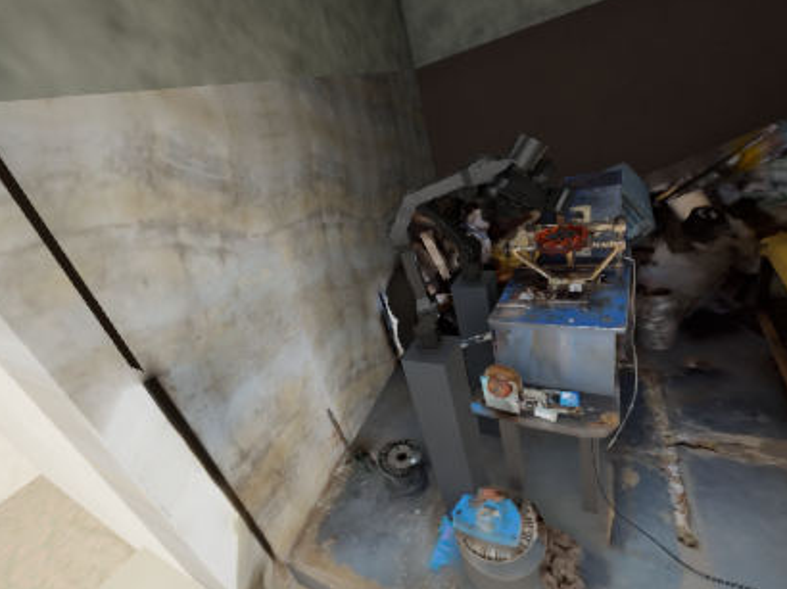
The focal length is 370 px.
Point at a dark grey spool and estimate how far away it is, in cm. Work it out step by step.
Pixel: (407, 482)
Opposite edges: (384, 475), (420, 463)
Apparent size = √((420 - 384)² + (475 - 463)²) = 38 px
Physical size ≈ 15.8 cm
Distance = focal length · physical size / apparent size = 370 · 15.8 / 38 = 153.8 cm
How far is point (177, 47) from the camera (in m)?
1.143
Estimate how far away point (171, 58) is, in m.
1.125
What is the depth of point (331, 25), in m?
1.880
